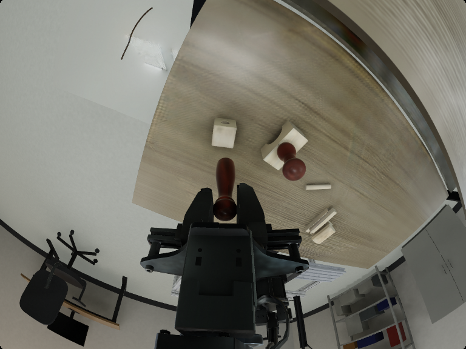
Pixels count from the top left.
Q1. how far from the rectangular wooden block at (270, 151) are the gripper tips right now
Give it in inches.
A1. about 5.0 inches

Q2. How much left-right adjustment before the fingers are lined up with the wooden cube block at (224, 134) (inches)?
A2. 0.2 inches left

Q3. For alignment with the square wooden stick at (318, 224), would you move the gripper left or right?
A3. right

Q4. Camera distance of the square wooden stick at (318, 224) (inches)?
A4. about 14.5 inches

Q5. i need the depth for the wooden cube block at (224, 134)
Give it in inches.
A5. about 9.7 inches

